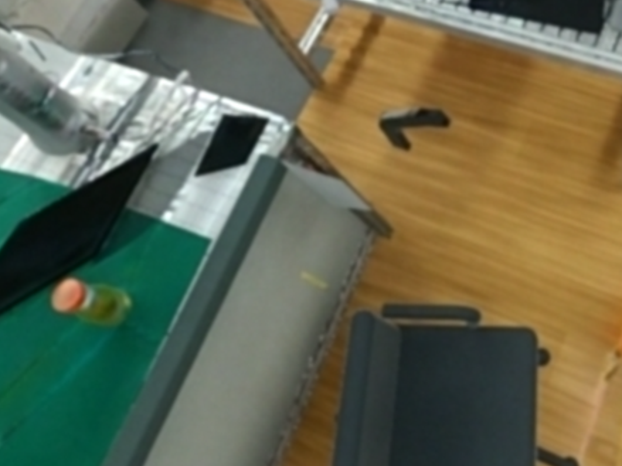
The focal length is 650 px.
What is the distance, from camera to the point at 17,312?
152.9 cm

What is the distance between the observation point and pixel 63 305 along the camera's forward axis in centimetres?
132.9

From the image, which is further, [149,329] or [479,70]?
[479,70]

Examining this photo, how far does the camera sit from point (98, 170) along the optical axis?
158.1 centimetres

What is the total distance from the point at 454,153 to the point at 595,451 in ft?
3.18

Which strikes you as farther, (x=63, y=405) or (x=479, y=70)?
(x=479, y=70)

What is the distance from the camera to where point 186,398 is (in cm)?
151.8

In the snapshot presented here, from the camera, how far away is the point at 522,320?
183.8 centimetres

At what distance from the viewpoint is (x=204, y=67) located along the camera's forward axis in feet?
8.44

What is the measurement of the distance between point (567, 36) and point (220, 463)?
1262 millimetres

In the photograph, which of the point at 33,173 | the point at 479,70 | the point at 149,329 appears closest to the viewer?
the point at 149,329

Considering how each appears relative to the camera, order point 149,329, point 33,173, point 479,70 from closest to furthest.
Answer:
1. point 149,329
2. point 33,173
3. point 479,70

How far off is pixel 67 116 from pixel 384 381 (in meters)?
0.86

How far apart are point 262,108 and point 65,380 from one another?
1237 mm

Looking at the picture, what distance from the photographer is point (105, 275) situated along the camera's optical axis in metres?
1.48

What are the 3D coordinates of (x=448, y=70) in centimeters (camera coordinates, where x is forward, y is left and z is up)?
(217.3, -46.8, 55.7)

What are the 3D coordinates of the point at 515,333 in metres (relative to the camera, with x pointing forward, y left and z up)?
(1.409, -0.448, -0.224)

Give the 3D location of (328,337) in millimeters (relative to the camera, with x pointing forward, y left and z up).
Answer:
(1967, -69, -291)

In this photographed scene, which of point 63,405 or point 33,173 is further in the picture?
point 33,173

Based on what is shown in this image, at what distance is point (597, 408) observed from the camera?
1.69 meters

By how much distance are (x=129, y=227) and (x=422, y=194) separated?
3.003 feet

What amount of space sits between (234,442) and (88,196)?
0.67m

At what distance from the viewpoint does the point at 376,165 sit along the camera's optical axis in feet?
7.12
